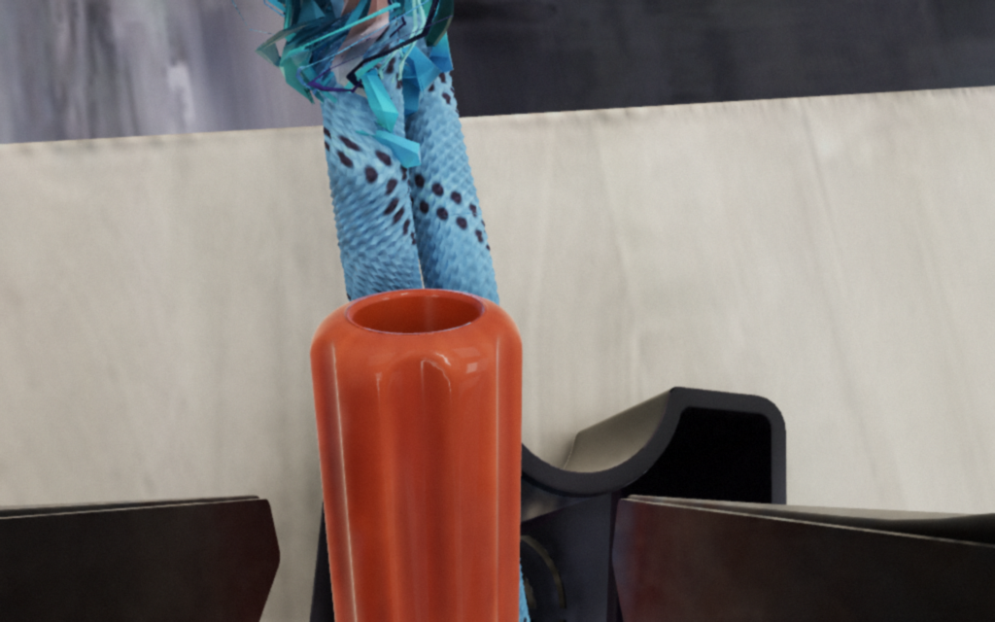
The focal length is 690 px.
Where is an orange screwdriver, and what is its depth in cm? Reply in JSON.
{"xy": [398, 409], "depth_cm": 8.4}
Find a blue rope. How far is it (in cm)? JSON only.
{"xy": [376, 151], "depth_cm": 10.0}
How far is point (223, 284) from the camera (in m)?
0.17
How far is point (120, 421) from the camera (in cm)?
16.2
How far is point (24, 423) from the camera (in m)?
0.16
